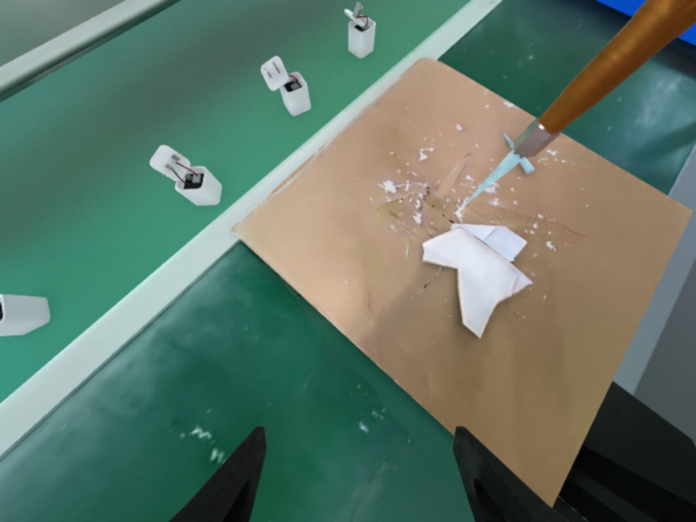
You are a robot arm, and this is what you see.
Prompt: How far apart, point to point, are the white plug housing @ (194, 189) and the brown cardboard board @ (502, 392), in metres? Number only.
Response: 0.373

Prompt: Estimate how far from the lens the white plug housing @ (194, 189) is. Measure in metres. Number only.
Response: 0.227

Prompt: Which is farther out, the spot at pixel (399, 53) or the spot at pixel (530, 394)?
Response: spot at pixel (399, 53)

